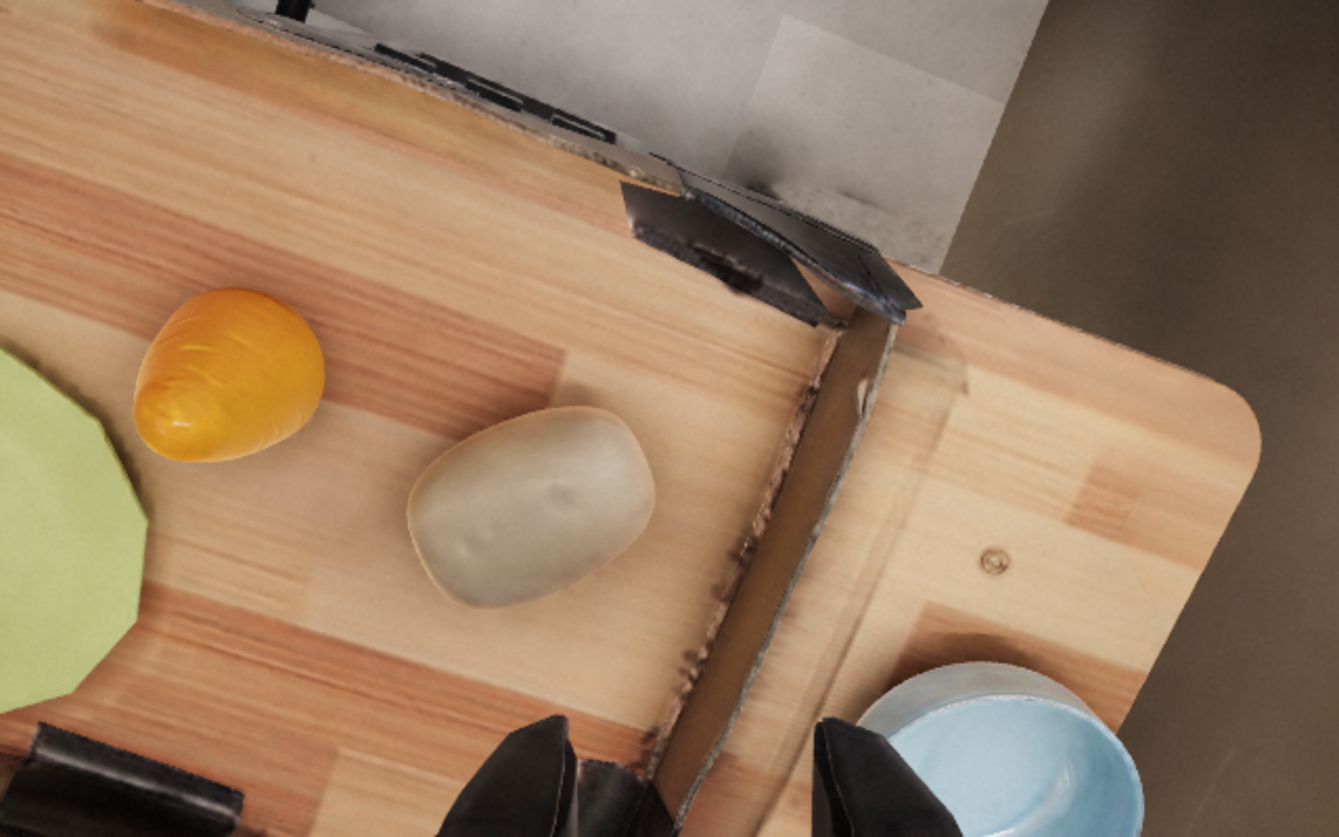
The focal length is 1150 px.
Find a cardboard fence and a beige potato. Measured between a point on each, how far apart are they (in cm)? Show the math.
Cardboard fence: pixel (693, 737), depth ≈ 28.6 cm
Beige potato: pixel (588, 486), depth ≈ 24.0 cm
Offset across the image ≈ 6.9 cm
Depth offset = 28.6 − 24.0 = 4.6 cm
Total distance = √(offset across the image² + depth offset²) = √(6.9² + 4.6²) = 8.3 cm
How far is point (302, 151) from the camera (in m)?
0.25
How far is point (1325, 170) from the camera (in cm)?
42.3
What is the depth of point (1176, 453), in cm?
28.5
